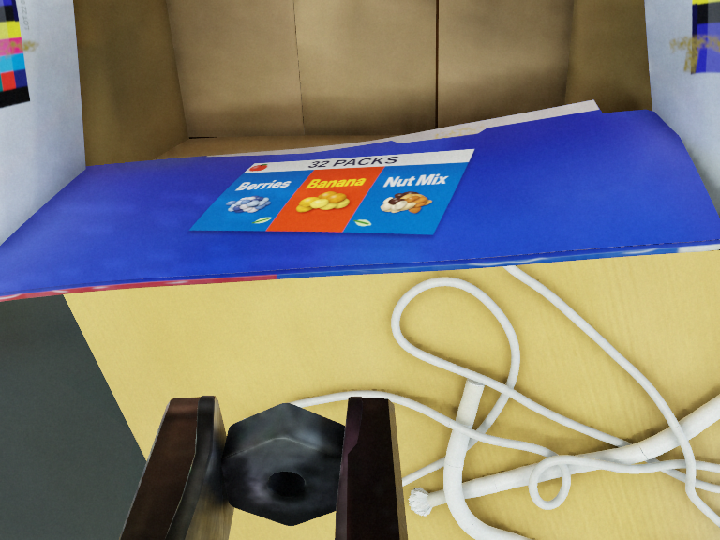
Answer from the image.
the curved thick white rope at 454,491 depth from viewpoint: 47.2 centimetres.
the hex nut at 265,476 distance to camera: 8.9 centimetres.
point 700,409 distance to camera: 44.5 centimetres.
the thin white rope at 689,483 camera range: 45.3 centimetres.
nearest pick (point 10,416, point 713,268): Point 713,268.
point 113,89 distance to camera: 30.9 centimetres.
more remote of point 312,22 and point 541,184: Point 312,22.
